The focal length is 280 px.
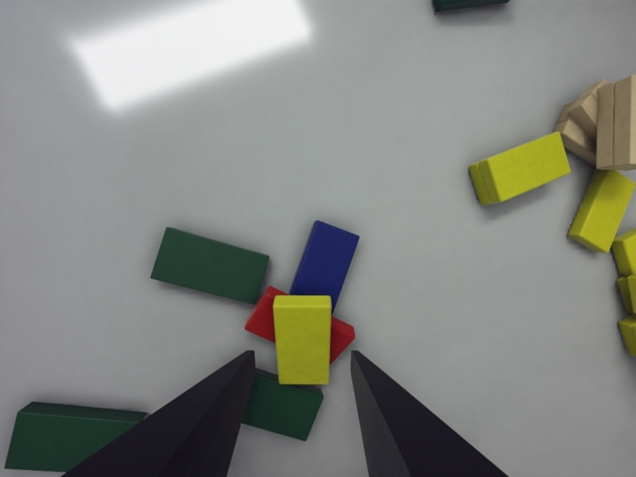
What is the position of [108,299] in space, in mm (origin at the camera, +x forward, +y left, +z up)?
(116, 85, -25)

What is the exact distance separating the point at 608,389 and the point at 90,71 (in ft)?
0.999

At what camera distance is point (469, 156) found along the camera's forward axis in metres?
0.145

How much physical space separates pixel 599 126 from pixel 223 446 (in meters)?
0.208

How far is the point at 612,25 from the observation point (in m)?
0.159

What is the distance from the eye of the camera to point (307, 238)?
0.130m

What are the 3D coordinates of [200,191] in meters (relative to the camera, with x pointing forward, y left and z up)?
(0.122, 0.050, 0.020)

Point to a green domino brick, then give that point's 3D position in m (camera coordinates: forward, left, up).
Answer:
(196,257), at (0.114, 0.049, -0.008)

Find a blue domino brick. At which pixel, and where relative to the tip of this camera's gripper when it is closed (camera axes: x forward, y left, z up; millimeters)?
(321,264), offset (13, -7, 36)

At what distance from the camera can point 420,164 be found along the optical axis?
5.50 inches

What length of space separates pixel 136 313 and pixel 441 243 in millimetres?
142

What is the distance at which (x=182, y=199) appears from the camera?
120mm

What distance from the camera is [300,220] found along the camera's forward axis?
0.130 metres

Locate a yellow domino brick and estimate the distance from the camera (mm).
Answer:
(313, 339), 109 mm

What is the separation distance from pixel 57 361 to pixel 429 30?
0.220m

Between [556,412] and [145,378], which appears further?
[556,412]

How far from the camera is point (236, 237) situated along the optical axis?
4.91 inches

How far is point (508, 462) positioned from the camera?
15.2 centimetres

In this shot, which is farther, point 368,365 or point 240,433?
point 240,433

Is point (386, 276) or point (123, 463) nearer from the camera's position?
point (123, 463)
